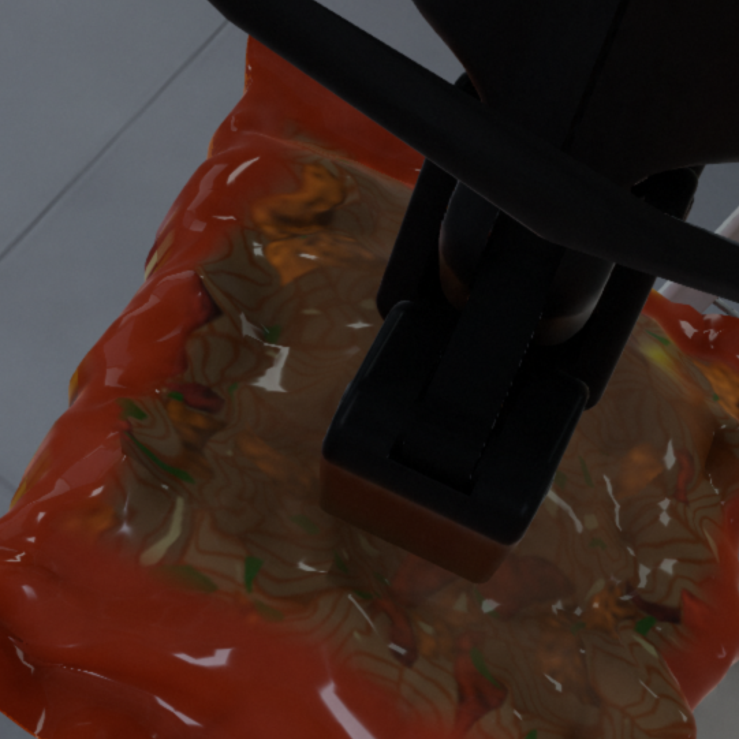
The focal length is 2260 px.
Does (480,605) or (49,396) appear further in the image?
(49,396)

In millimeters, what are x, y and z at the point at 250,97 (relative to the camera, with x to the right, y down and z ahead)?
(-22, -51, 423)

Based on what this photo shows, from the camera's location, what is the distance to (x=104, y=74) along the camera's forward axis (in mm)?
1651

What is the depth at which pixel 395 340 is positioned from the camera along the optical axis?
0.917 feet

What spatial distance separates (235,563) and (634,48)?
123 mm

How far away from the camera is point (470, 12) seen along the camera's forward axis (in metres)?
0.26

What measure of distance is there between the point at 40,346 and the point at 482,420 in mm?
1251

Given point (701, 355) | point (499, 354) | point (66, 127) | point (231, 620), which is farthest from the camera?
point (66, 127)

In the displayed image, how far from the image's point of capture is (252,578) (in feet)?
1.13

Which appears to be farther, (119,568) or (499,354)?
(119,568)

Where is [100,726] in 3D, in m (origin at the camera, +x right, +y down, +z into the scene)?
(-0.040, 0.053, 0.339)

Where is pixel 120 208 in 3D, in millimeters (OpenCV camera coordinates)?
(-175, -114, 1593)

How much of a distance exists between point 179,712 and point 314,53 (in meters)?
0.21

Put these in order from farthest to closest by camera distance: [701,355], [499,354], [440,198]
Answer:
[701,355] > [440,198] > [499,354]

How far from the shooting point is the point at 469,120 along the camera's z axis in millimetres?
160

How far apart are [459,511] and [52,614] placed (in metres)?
0.09

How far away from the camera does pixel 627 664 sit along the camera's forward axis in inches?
14.38

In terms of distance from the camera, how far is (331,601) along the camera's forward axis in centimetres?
34.4

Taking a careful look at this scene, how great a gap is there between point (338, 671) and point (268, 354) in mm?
59

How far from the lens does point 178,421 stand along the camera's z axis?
0.36 m

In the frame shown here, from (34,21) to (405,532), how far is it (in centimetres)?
139.4

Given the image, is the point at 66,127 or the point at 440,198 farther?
the point at 66,127

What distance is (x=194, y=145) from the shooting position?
1.65 meters
